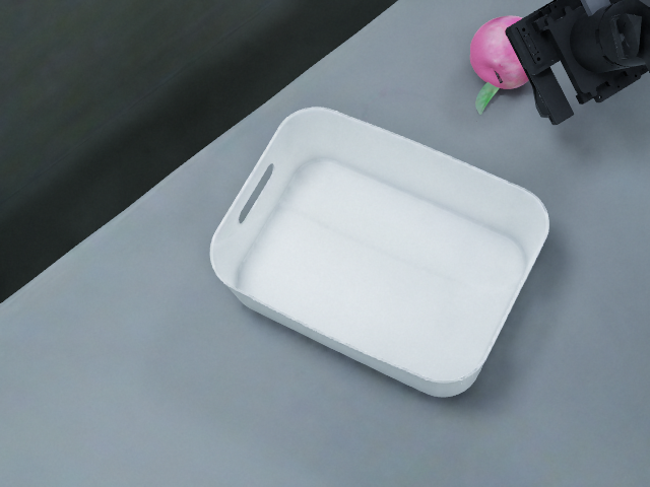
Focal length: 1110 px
Depth comparison of the point at x=96, y=147 and the point at x=66, y=276: the farther is the point at x=96, y=147.
The distance from the point at x=11, y=251 to the white box seen at x=401, y=215 is fifty-four centimetres.
The z-distance from the camera to the point at x=199, y=159 is one hundred eighteen centimetres.
Measured from the camera, the point at x=484, y=110 is one hundred eighteen centimetres away.
Along the camera's viewing axis, the white box seen at x=401, y=215 is one hundred thirteen centimetres out.
The point at x=11, y=251 lies at roughly one hundred thirty-nine centimetres from the camera.
